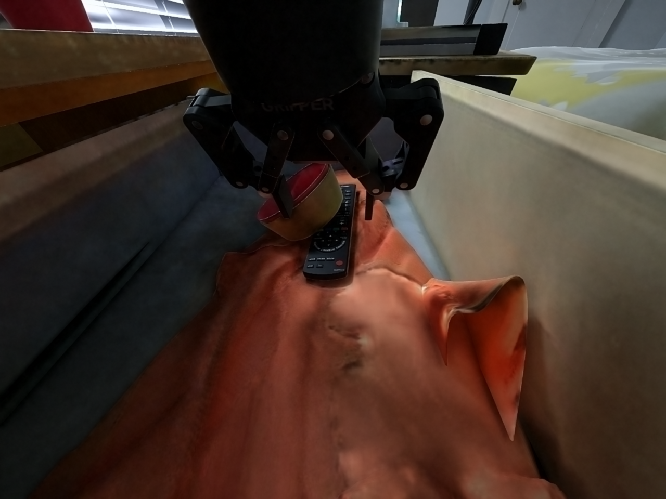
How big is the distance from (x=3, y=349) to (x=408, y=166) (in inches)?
13.07

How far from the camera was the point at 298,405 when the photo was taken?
0.471 ft

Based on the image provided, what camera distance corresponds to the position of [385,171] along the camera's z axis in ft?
0.527

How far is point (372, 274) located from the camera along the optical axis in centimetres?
24.5

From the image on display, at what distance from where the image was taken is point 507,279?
14.8cm

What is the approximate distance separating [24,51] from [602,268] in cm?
31.3

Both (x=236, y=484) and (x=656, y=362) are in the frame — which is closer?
(x=656, y=362)

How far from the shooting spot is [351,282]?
0.806 ft

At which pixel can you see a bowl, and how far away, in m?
(329, 206), 0.281 m

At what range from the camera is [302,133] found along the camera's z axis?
131mm

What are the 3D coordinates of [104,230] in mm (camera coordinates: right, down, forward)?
(-256, -22, 256)

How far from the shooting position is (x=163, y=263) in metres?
0.311

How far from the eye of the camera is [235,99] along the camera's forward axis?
117 millimetres

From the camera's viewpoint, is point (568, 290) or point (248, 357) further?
point (248, 357)

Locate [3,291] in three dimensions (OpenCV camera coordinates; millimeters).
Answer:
(-257, 33, 178)

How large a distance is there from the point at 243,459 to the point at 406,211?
368 mm

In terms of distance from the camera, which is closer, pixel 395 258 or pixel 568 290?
pixel 568 290

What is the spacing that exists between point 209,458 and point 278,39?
227mm
